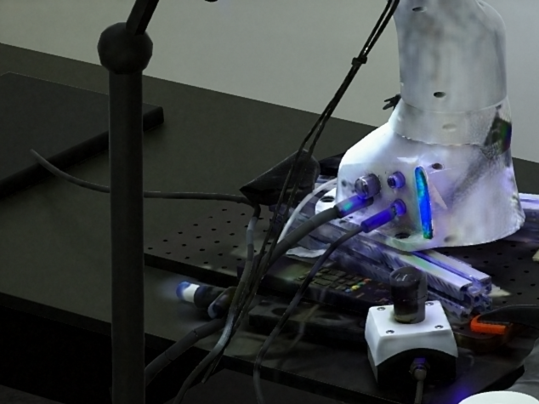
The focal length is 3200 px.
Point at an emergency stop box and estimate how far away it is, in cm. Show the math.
Pixel: (411, 330)
Endpoints: (364, 331), (448, 320)
Span in pixels = √((448 − 364)² + (331 − 320)²) = 85 px
True span ≈ 8.7 cm
Distance from the camera = focal length × true span ÷ span in pixels = 3200 × 8.7 ÷ 85 = 327.5 cm
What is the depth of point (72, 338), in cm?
350.8
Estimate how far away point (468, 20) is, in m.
3.185
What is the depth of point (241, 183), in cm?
362.5
